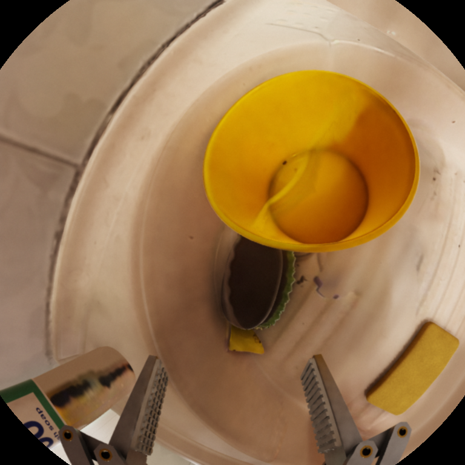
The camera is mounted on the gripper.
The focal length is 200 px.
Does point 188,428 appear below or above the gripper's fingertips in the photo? Below.
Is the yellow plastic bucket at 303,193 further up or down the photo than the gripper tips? Up.
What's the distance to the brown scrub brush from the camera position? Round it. 0.19m.
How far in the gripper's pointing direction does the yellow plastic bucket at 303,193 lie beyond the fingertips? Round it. 0.15m.
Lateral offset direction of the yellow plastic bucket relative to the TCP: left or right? Right.
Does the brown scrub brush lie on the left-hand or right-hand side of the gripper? Right.
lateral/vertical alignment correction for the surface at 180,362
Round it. Left: 0.05m and down: 0.05m.
